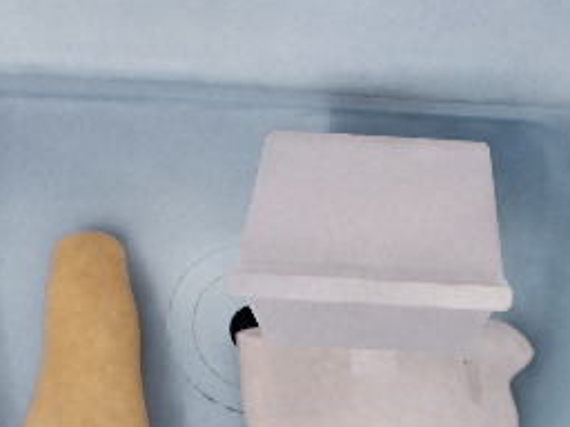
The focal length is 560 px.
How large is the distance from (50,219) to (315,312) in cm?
13.4

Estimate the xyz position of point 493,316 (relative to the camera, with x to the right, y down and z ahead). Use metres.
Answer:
(0.070, 0.034, 0.175)

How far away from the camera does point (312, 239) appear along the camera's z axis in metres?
0.083

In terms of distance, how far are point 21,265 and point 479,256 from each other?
16.7 cm

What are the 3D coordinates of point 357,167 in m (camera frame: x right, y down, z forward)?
(0.012, -0.007, 0.093)

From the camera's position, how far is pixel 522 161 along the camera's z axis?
0.167m

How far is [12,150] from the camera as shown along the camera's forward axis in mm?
195

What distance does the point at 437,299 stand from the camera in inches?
2.78

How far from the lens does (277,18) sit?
0.396 feet

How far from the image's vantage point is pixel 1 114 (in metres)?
0.194

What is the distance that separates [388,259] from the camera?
0.259 ft

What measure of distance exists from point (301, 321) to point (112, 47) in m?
0.073

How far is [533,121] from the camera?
160 mm

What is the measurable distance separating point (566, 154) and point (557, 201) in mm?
15

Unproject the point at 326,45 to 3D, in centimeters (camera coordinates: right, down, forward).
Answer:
(0.9, -3.4, 12.0)

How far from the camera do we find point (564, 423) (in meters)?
0.157

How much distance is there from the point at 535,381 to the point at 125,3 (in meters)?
0.159

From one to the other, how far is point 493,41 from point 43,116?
139mm
